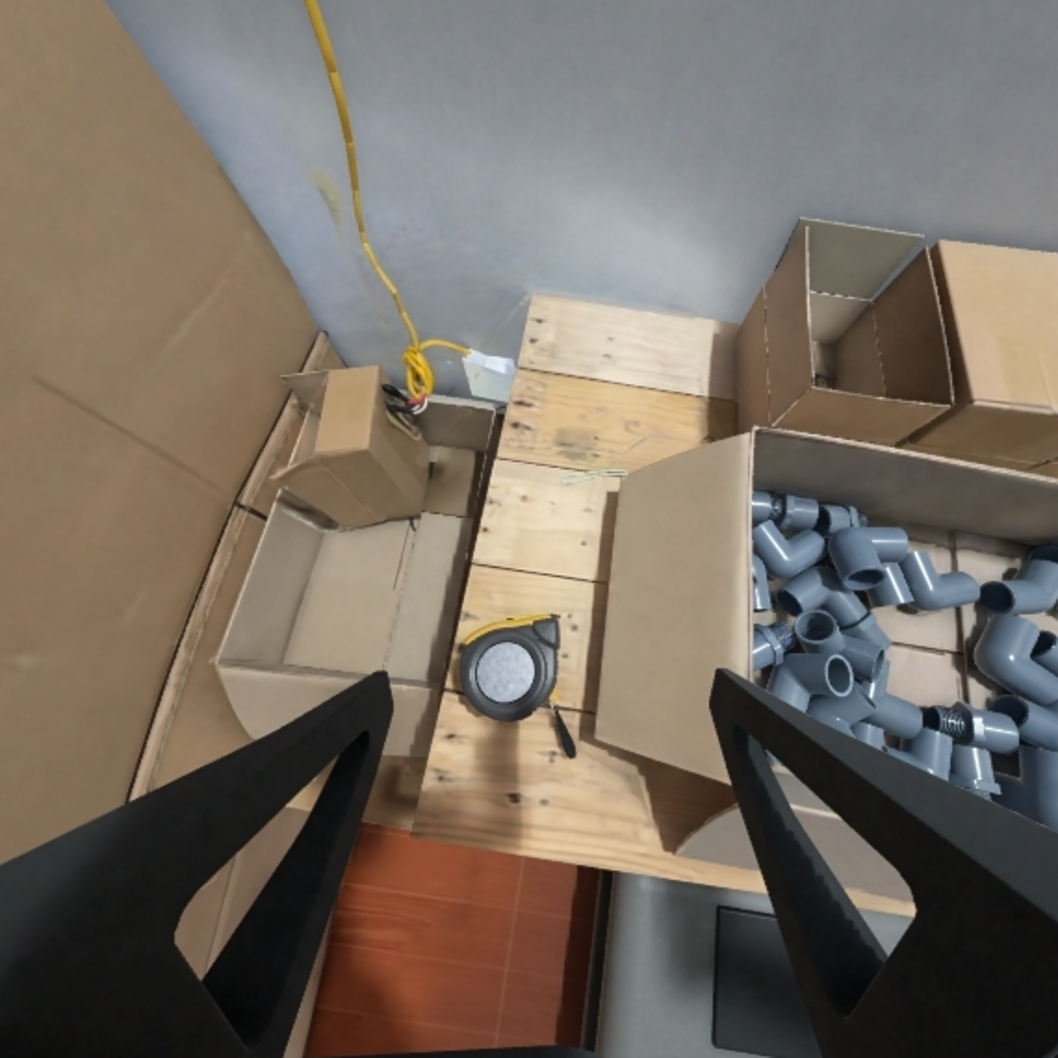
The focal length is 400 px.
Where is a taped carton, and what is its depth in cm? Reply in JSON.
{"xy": [1018, 372], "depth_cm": 27.2}
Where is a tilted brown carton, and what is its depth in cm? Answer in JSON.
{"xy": [353, 479], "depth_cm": 41.9}
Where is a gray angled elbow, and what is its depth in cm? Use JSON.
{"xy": [1031, 576], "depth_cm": 30.4}
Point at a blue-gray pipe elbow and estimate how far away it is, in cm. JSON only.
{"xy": [819, 678], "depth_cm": 25.8}
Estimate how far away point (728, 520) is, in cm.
24.3
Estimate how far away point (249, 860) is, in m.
0.49
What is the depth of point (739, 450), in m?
0.25
